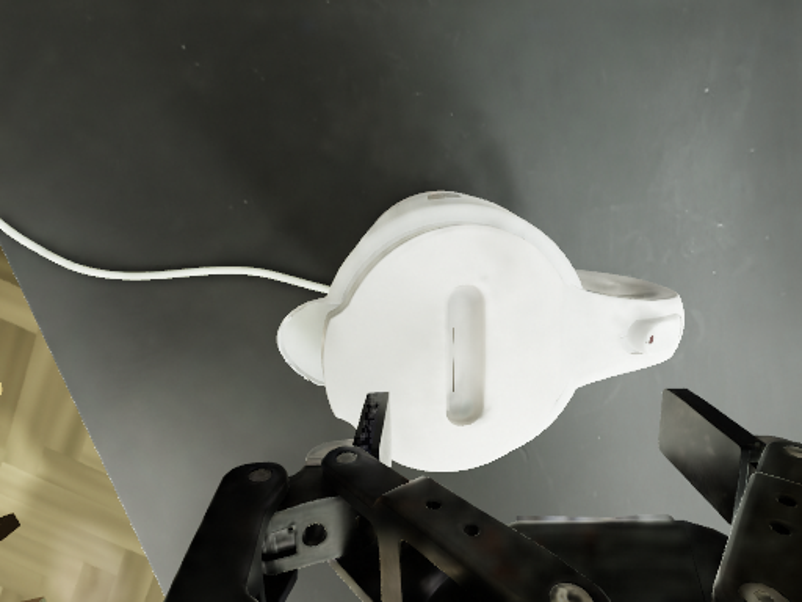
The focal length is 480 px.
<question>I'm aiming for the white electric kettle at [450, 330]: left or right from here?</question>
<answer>left</answer>
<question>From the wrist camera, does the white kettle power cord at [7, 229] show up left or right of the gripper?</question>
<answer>left</answer>
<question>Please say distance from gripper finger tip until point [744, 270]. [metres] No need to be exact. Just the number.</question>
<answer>0.31</answer>
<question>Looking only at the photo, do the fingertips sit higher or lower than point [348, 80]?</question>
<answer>lower</answer>
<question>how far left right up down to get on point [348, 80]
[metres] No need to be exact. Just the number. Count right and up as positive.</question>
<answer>[-0.09, 0.15]</answer>
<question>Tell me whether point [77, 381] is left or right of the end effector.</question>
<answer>left</answer>
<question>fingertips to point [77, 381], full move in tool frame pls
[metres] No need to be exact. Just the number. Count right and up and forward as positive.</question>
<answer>[-0.34, -0.10, 0.24]</answer>
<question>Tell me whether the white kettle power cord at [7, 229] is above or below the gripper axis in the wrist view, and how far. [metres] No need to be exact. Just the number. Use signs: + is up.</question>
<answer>0.04</answer>
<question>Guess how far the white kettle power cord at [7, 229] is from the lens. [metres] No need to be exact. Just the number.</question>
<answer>0.40</answer>
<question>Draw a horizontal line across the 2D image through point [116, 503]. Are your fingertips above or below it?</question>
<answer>above</answer>
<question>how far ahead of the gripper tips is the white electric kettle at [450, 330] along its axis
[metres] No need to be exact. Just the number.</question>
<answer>0.04</answer>
